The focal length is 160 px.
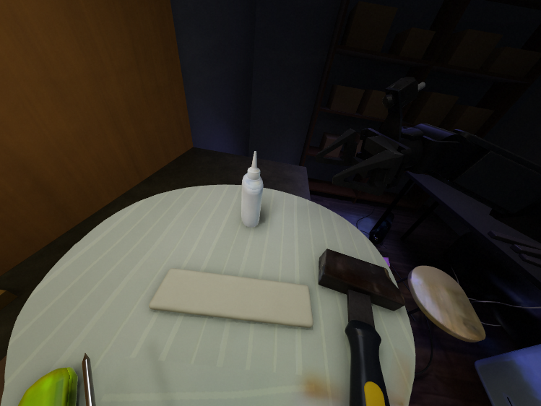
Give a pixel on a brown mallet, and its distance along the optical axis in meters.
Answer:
(363,287), 0.172 meters

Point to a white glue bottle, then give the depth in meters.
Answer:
(253, 206), 0.219 meters

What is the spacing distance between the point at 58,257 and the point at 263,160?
0.640 metres

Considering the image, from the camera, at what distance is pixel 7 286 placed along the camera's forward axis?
0.255m

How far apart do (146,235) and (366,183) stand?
32.4 cm

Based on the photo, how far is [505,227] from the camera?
0.875 m

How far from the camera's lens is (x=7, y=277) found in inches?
10.38

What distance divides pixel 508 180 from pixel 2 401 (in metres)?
0.588

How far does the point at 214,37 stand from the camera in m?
0.846

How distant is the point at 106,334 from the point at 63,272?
0.089 m

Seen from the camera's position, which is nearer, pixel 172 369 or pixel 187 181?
pixel 172 369

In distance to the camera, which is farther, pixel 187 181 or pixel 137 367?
pixel 187 181

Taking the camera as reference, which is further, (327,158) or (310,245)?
(327,158)

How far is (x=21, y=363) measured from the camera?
11.9 centimetres

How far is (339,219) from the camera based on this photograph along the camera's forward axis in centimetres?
29.0

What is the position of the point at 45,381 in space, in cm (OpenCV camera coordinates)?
(-14.4, 11.5, 10.5)

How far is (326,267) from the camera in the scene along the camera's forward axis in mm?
184

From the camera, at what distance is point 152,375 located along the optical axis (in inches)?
4.80

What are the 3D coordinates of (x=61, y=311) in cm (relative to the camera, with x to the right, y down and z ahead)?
(-18.2, 9.5, 14.4)
